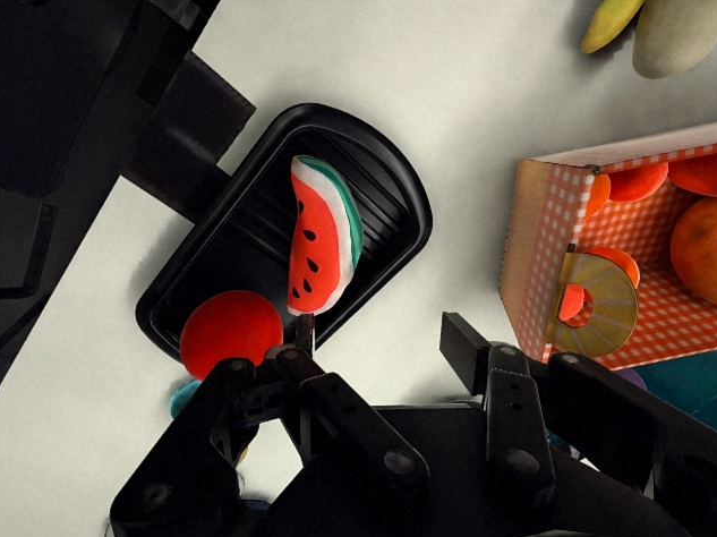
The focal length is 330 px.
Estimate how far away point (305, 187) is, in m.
0.22
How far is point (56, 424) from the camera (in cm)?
35.3
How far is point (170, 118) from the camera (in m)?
0.23
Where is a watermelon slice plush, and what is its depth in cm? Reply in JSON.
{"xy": [317, 233], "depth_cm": 23.5}
